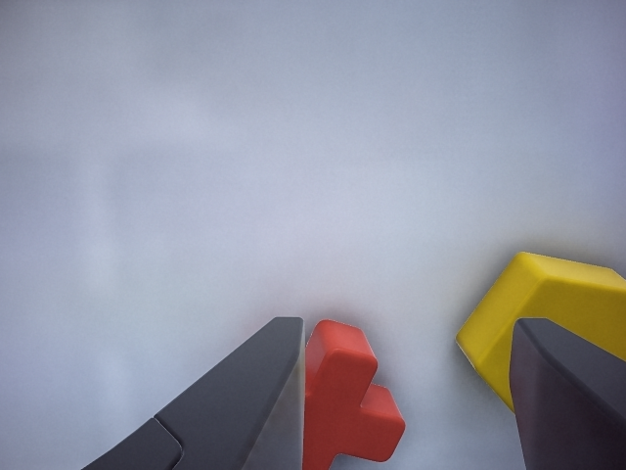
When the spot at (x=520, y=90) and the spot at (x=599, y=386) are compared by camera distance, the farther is the spot at (x=520, y=90).
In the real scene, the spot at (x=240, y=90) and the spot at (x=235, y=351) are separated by 0.059 m, point to point.
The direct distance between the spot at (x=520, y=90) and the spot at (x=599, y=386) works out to 0.078 m.
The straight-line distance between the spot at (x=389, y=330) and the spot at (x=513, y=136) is 0.045 m.
